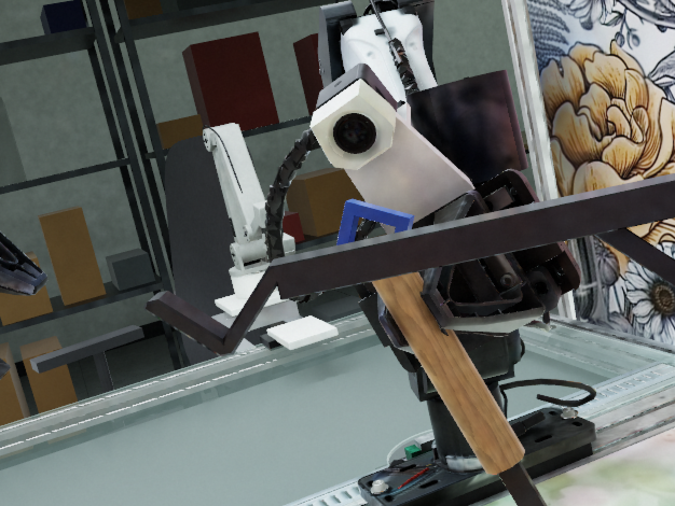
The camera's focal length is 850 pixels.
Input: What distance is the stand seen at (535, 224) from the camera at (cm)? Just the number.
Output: 18.2
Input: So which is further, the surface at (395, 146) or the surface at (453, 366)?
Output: surface at (395, 146)
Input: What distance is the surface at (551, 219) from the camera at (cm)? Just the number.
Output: 18.2
